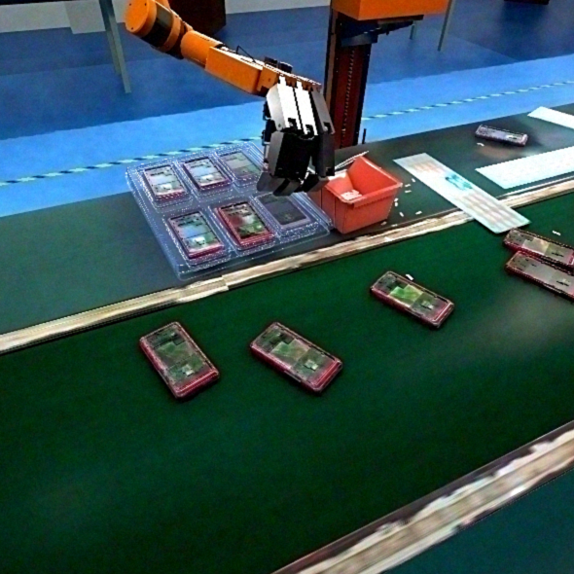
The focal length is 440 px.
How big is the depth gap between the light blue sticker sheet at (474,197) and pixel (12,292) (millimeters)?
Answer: about 241 mm
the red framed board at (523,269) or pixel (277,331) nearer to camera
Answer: pixel (277,331)
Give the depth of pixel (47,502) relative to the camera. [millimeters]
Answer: about 471 mm
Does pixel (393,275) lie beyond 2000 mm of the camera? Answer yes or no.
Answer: no
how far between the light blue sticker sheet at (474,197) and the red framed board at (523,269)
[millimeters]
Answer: about 236 mm
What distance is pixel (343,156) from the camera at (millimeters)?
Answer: about 1072 mm
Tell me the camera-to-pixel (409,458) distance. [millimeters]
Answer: about 519 mm
